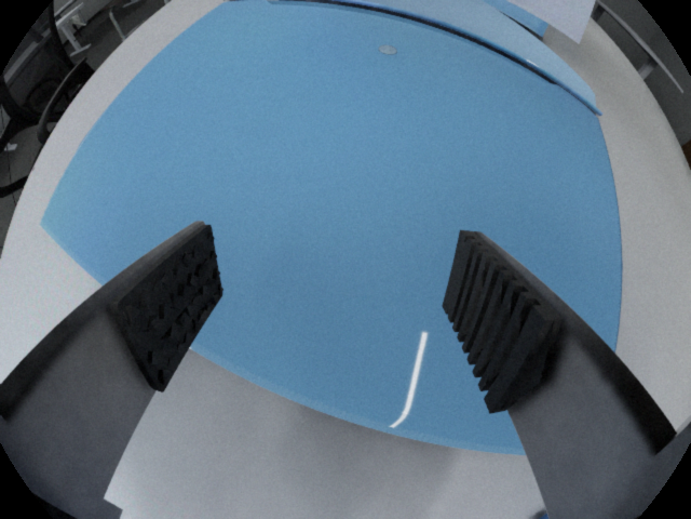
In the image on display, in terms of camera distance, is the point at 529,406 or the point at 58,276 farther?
the point at 58,276

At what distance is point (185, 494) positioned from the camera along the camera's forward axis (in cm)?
6.5

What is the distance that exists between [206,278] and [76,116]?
22.1cm

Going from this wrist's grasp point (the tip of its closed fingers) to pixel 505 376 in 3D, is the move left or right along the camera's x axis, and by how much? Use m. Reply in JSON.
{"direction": "right", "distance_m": 0.032}

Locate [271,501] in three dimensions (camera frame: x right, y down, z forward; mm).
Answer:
(-27, 89, 68)

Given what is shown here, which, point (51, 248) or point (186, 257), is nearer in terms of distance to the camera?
point (186, 257)

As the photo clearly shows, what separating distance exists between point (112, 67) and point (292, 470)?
311 millimetres

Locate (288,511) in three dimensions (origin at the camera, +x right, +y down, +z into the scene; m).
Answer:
(-0.021, 0.093, 0.067)

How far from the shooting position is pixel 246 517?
0.213ft

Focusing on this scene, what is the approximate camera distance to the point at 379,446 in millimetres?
76

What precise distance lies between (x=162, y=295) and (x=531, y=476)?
0.490 feet

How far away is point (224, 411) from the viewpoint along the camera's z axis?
7.7 centimetres

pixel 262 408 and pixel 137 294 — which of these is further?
pixel 262 408

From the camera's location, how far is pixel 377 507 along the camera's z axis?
69 millimetres

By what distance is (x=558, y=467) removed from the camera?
0.023 metres

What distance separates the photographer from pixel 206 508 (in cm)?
6.4

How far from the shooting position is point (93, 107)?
0.115m

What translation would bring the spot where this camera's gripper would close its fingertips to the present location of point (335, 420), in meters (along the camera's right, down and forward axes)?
(-0.001, 0.051, 0.008)

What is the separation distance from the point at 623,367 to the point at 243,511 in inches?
4.79

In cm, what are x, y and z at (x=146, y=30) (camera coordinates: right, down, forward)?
(-19.8, -22.7, 14.4)

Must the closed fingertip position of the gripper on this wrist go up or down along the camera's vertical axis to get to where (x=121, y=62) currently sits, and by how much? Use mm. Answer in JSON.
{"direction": "up", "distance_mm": 173}

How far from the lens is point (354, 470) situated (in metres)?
0.073

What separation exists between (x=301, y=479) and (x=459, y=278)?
0.279 feet

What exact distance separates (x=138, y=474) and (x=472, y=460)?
139 mm

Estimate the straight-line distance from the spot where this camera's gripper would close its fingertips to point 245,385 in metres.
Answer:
0.052
